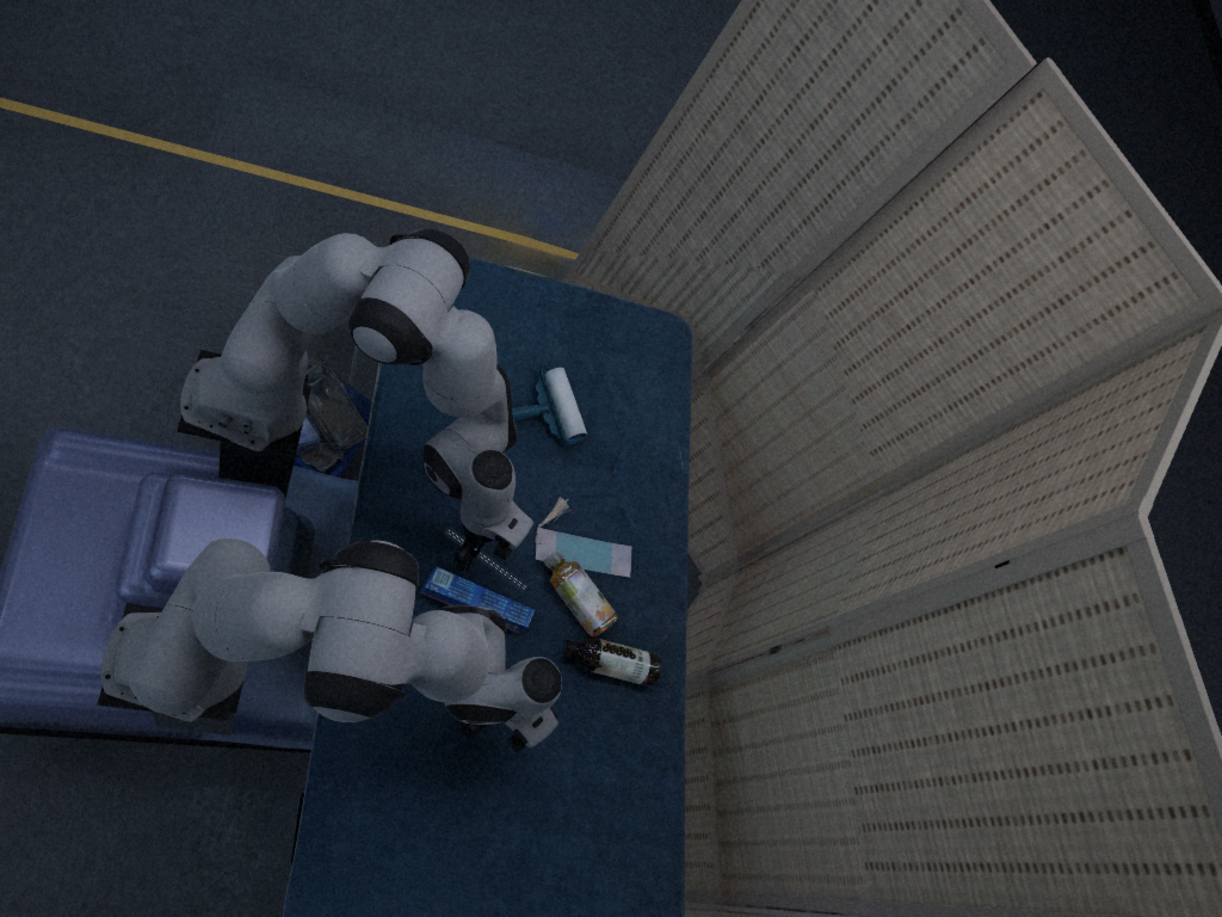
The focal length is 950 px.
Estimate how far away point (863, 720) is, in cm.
168.3
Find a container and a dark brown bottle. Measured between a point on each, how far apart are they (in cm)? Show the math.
Container: at (329, 399), depth ≈ 245.7 cm
Dark brown bottle: at (610, 654), depth ≈ 184.6 cm
Gap across the image ≈ 90.3 cm
Depth gap = 245.7 − 184.6 = 61.1 cm
Straight-line distance = √(gap across the image² + depth gap²) = √(90.3² + 61.1²) = 109.0 cm
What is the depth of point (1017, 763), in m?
1.369
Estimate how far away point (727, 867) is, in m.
2.089
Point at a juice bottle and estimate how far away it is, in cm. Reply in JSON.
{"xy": [592, 605], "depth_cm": 187.9}
